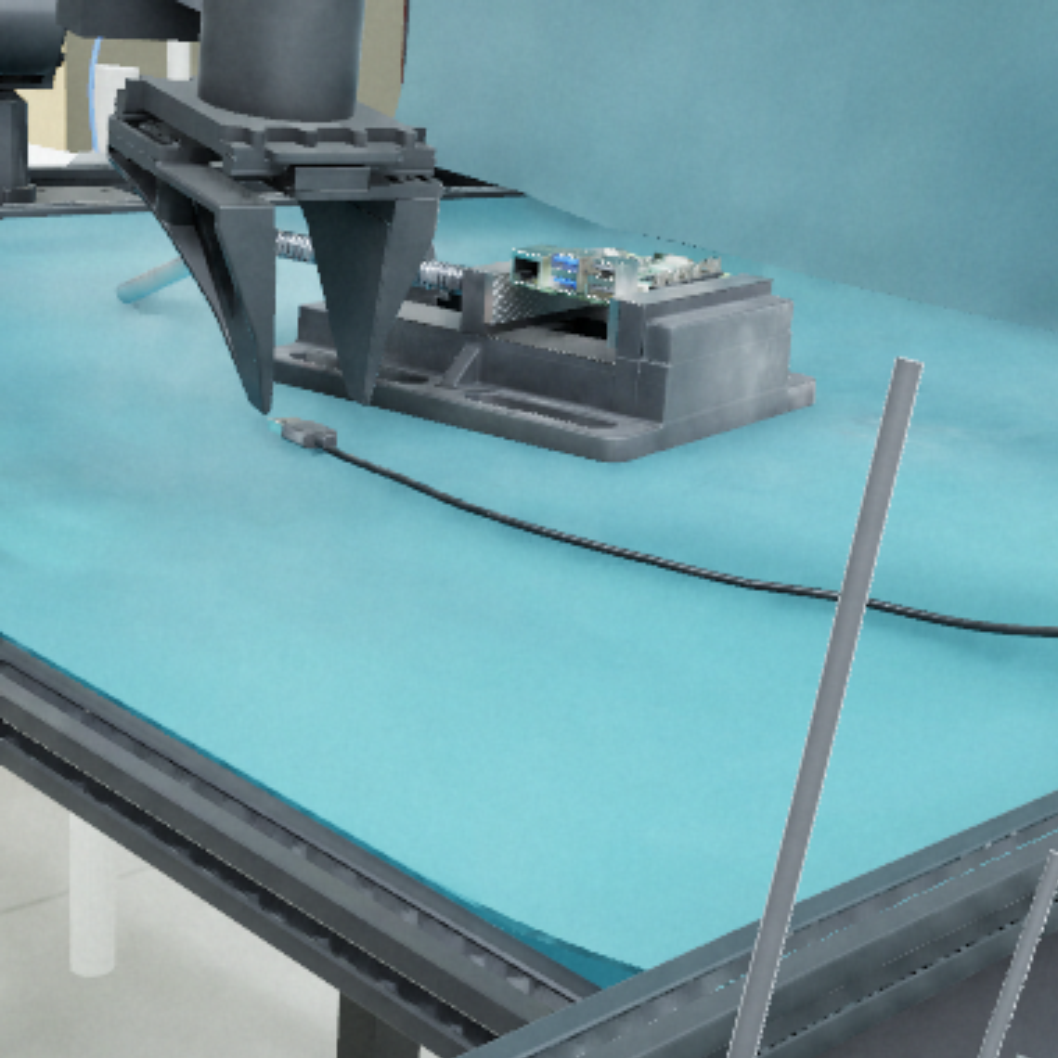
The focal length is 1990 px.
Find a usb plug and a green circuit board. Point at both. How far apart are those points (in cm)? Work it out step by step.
Usb plug: pixel (324, 438), depth ≈ 72.9 cm
Green circuit board: pixel (588, 265), depth ≈ 78.4 cm
Offset in the image plane ≈ 11.7 cm
Depth offset = 78.4 − 72.9 = 5.5 cm
Distance = √(offset in the image plane² + depth offset²) = √(11.7² + 5.5²) = 12.9 cm
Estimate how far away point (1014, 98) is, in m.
1.134
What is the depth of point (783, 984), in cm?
35.3
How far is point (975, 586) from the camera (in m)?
0.644
